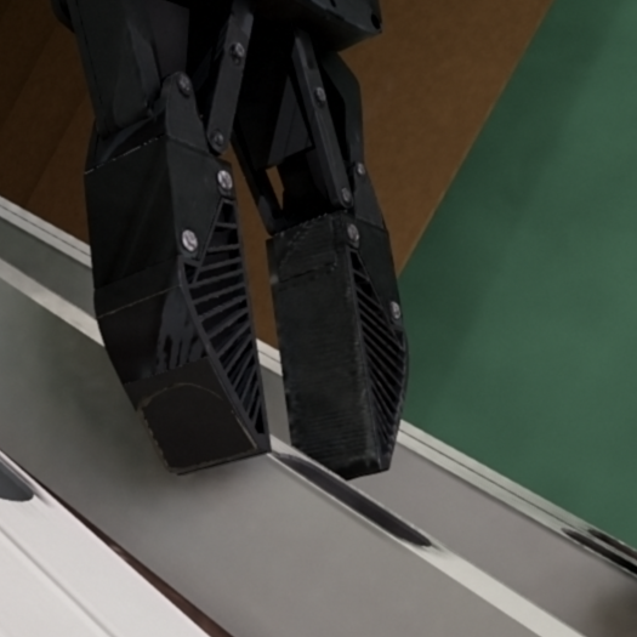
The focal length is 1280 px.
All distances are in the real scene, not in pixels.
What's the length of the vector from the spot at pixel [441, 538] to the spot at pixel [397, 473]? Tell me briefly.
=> Roughly 2.3 cm in a straight line.
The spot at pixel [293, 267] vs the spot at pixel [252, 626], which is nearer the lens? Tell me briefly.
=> I'd say the spot at pixel [252, 626].
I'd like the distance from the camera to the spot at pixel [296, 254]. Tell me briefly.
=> It's roughly 34.0 cm from the lens.
